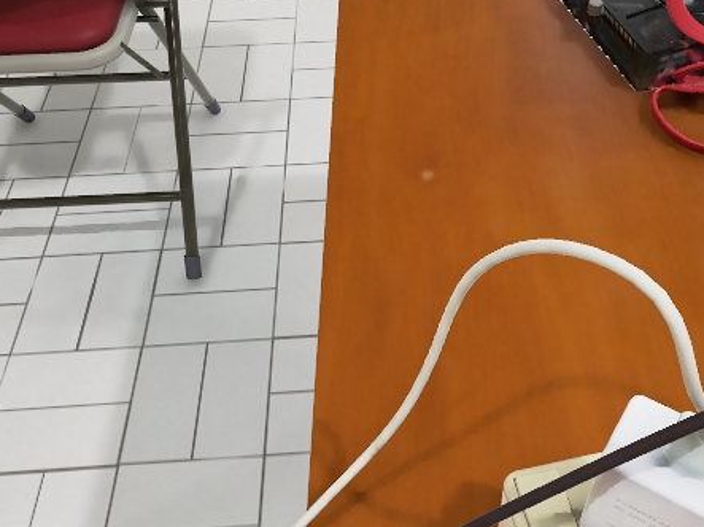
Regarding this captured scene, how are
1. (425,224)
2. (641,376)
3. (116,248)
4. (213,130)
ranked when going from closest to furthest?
(641,376), (425,224), (116,248), (213,130)

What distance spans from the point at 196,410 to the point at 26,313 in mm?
356

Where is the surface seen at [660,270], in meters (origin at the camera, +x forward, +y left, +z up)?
(0.337, -0.135, -0.003)

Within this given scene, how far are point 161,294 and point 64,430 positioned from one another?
0.262 m

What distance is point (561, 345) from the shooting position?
31.7cm

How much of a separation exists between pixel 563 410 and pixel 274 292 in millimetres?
1043

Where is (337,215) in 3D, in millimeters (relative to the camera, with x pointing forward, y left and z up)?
(375, 6, 23)

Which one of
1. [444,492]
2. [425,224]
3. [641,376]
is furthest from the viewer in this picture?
[425,224]

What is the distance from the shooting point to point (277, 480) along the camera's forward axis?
1.104 m

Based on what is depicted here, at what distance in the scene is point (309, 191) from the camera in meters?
1.469

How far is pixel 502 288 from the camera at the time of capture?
1.111 feet

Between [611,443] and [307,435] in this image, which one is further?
[307,435]

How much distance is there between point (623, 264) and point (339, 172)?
24.9 centimetres

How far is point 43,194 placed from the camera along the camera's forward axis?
4.979ft

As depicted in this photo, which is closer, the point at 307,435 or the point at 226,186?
the point at 307,435

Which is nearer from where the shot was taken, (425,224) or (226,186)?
(425,224)

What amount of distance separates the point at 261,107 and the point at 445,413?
1407 millimetres

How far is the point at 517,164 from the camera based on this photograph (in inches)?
15.28

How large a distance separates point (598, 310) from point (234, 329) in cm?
99.8

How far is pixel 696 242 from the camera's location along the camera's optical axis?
34.6 centimetres

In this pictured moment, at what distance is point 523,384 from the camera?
306 millimetres

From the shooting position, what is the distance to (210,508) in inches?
42.79

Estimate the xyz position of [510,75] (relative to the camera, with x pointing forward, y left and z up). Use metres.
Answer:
(0.435, -0.089, 0.105)
